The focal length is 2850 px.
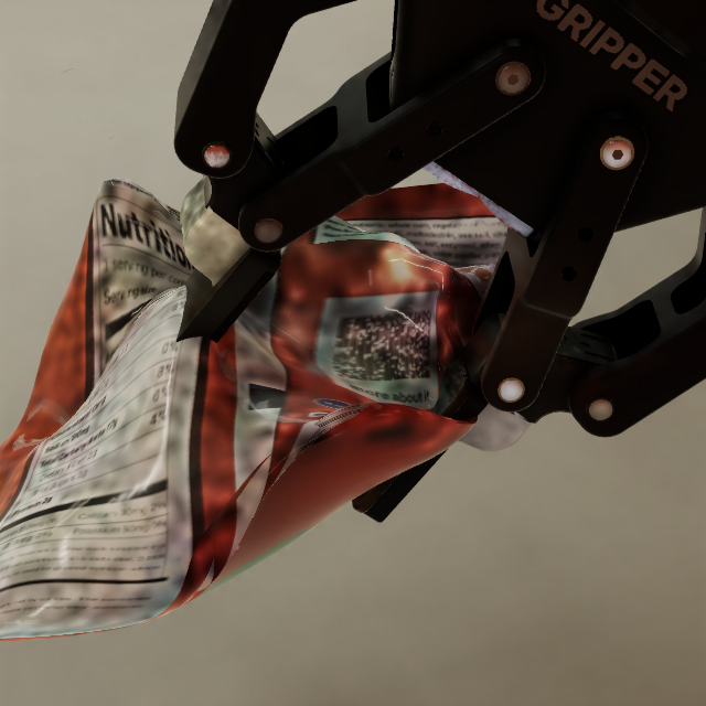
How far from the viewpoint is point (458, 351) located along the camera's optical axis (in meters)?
0.59

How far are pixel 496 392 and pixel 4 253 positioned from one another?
22.5 centimetres

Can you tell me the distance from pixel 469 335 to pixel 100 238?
8.1 cm

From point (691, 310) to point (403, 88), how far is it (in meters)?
0.08

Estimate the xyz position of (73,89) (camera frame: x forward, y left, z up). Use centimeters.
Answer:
(82.1, 8.0, 7.6)

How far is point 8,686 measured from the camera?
2.128ft

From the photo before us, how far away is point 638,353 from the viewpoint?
0.58m

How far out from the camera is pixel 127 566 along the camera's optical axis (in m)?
0.55

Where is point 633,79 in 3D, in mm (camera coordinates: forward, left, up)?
(549, -54, 53)

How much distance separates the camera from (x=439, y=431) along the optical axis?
1.875 feet

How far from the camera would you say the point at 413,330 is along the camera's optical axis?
600 mm

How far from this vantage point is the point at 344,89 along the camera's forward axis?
573 mm

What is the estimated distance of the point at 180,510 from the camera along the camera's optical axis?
55.3 centimetres

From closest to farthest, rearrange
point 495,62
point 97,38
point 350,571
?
point 495,62
point 350,571
point 97,38

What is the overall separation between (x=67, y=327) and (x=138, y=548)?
0.08m

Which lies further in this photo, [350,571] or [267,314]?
[350,571]

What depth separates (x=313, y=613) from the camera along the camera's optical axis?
0.67 metres

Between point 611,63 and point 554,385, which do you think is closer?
point 611,63

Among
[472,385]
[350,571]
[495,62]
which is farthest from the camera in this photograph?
[350,571]

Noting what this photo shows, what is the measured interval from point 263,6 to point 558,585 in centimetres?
19.8

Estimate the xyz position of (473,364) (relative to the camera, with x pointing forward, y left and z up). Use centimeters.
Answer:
(58.7, -2.5, -0.2)

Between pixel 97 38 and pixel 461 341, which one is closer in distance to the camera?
pixel 461 341

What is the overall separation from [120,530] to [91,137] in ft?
0.88
